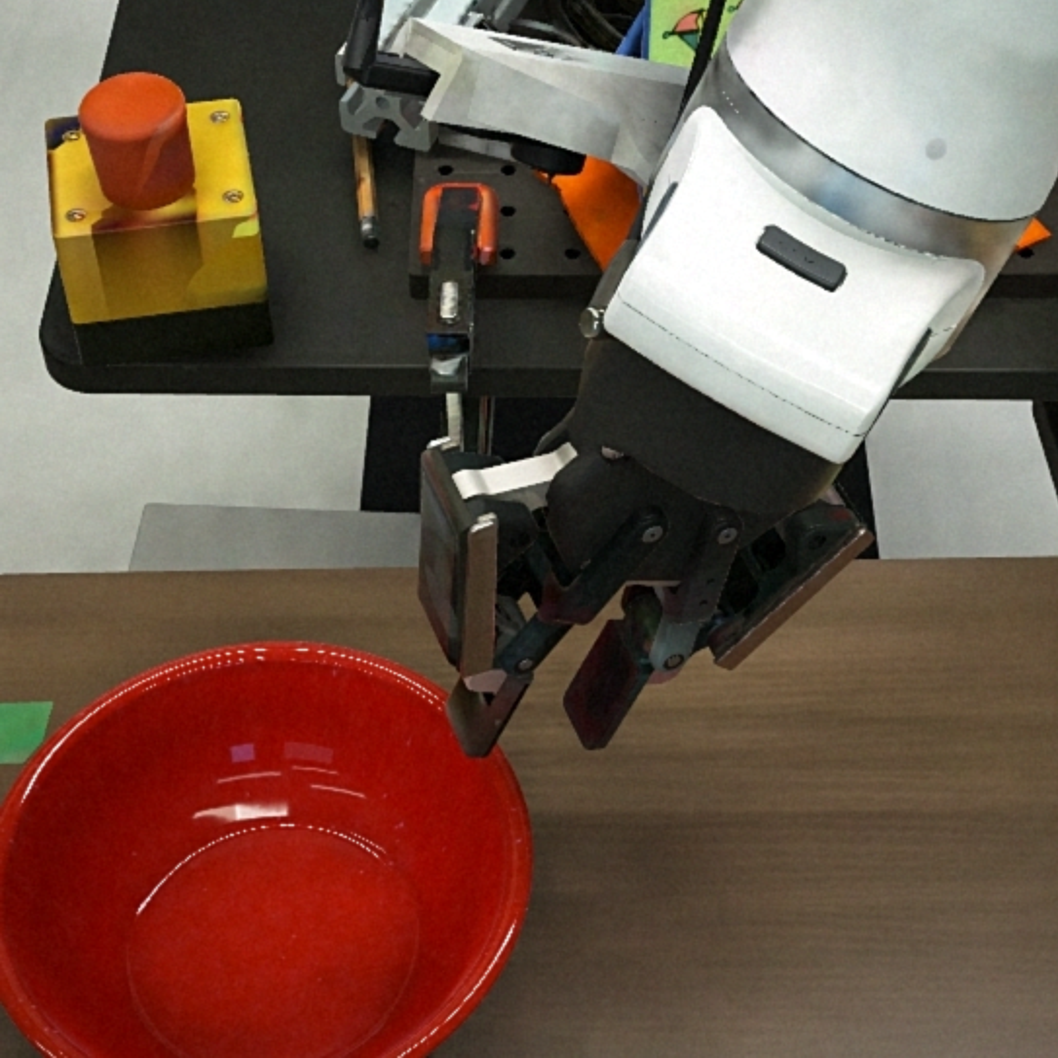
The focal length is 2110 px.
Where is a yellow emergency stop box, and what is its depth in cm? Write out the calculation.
Pixel: (160, 238)
Edge pixels: (134, 72), (172, 358)
Size in pixels = √((172 − 134)² + (358 − 72)²) = 289 px
Actual size ≈ 11.0 cm
Depth = focal length × actual size ÷ size in pixels = 2110 × 11.0 ÷ 289 = 80.3 cm
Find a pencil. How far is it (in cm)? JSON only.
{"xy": [365, 158], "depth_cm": 86.8}
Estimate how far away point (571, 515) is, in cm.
55.6
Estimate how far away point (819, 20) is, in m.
0.475
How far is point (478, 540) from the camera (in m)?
0.538
